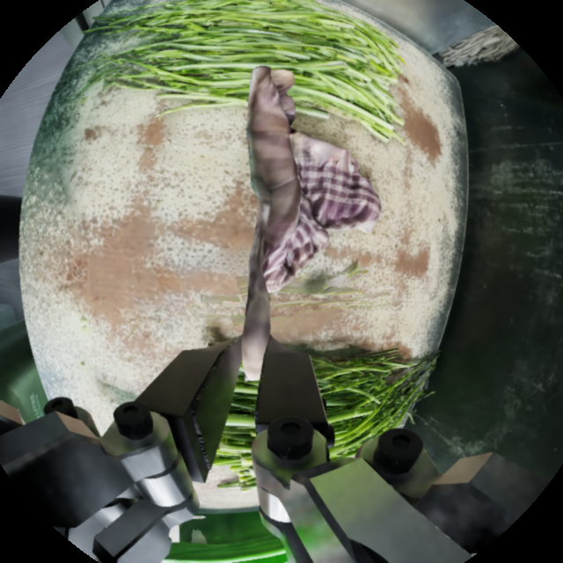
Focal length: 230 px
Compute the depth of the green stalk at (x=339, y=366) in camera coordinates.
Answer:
25.8 cm
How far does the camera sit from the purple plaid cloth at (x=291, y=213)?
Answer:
12.1 cm
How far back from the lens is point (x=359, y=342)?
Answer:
28.2 cm
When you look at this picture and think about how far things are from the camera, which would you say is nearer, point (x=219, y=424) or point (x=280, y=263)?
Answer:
point (x=219, y=424)
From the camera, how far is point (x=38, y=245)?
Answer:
14.8 cm
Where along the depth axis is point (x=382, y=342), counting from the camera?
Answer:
29.5 cm
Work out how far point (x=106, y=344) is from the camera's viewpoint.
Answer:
19.4 cm
